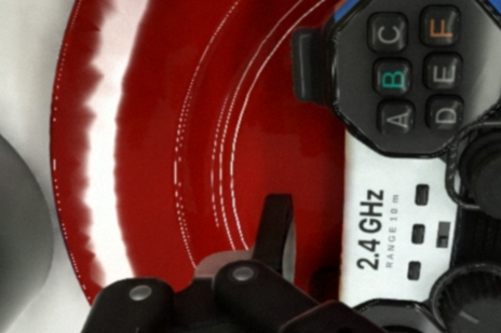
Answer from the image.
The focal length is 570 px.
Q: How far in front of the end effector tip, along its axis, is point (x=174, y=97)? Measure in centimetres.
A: 1.8 cm
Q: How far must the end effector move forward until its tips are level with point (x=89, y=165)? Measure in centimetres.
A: 1.1 cm
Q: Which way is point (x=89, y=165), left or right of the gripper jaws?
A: left
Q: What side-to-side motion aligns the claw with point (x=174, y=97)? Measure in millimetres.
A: left by 80 mm
